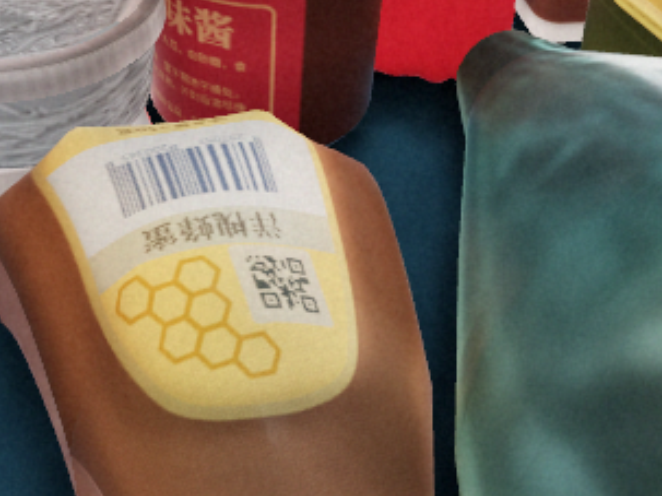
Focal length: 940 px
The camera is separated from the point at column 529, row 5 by 27.8 cm.
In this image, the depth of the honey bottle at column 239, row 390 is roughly 13.5 cm.
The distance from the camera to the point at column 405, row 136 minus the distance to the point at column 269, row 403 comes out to 10.8 cm.
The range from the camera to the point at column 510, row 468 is 10.4 cm.
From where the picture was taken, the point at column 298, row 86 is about 21.2 cm away.
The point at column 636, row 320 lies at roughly 9.5 cm from the camera.
